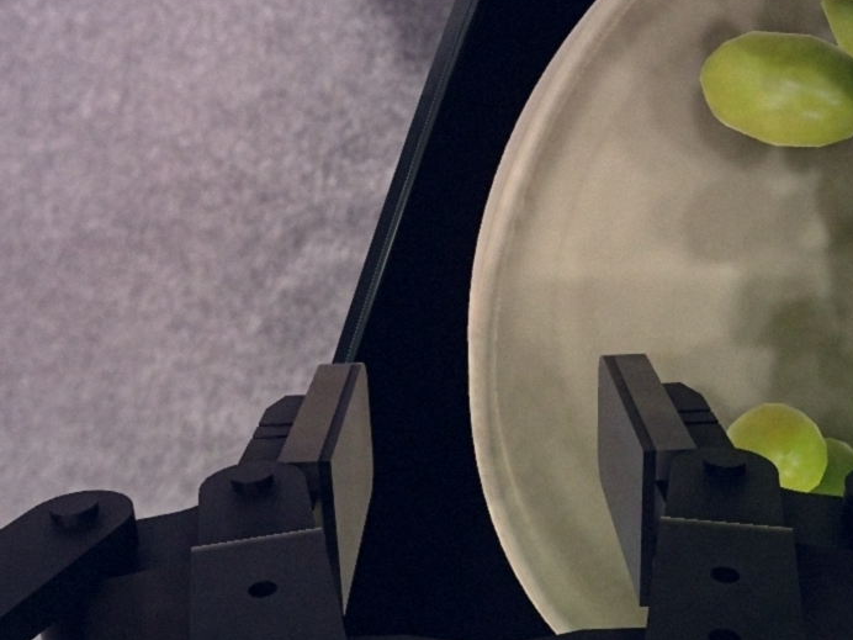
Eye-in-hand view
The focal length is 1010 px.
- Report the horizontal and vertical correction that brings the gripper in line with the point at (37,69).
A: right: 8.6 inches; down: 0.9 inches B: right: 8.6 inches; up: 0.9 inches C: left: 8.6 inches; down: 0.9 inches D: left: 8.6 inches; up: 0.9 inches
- D
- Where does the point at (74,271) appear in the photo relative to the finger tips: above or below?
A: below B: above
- B
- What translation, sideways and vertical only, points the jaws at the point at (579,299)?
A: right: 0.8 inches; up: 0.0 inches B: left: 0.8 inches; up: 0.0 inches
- A
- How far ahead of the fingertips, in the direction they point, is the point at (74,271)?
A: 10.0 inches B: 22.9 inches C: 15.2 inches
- C
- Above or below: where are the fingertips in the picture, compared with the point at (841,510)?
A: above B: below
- A
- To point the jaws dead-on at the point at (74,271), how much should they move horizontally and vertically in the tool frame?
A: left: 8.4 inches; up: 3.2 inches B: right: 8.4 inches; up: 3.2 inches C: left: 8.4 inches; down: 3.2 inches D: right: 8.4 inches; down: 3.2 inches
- C
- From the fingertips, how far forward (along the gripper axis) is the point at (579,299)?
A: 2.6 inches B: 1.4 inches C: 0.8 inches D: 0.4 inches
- A
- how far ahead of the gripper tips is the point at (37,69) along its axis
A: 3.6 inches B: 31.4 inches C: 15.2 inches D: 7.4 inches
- C
